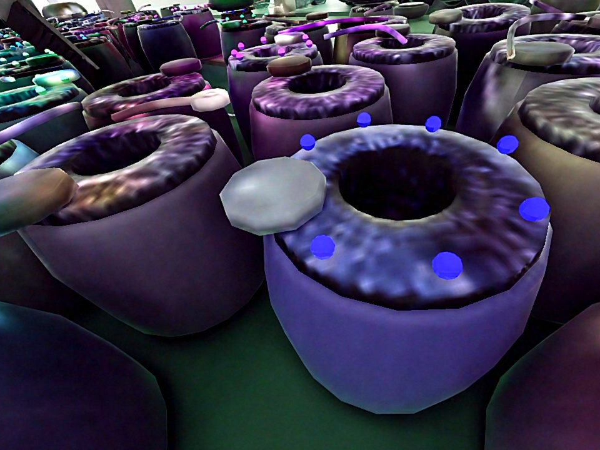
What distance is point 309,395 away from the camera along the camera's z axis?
0.06 m

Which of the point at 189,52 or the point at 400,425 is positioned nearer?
the point at 400,425

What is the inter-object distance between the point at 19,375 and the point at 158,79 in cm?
10.8

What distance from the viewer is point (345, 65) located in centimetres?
9.0

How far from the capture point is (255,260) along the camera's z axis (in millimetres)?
76

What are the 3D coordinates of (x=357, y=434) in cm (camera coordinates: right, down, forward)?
(1.3, 4.6, 5.5)

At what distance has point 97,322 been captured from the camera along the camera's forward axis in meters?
0.09

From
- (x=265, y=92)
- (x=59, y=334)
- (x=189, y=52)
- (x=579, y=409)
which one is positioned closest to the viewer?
(x=579, y=409)

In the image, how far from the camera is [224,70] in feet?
1.00

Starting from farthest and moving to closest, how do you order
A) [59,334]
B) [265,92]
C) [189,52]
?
[189,52]
[265,92]
[59,334]

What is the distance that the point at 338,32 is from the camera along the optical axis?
11.0cm

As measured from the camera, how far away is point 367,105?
69 millimetres

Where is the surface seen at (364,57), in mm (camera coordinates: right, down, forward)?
(27, -68, 100)

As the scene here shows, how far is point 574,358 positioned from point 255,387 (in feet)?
0.21

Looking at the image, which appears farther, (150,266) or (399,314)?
(150,266)

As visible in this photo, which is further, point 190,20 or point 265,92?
point 190,20

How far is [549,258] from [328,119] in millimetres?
61

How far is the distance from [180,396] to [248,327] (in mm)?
22

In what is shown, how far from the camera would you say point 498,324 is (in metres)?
0.03

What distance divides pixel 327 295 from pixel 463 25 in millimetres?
156

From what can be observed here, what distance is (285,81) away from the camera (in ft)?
0.28

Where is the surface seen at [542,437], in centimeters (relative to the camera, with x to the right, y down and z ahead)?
(3.2, 2.8, 3.0)
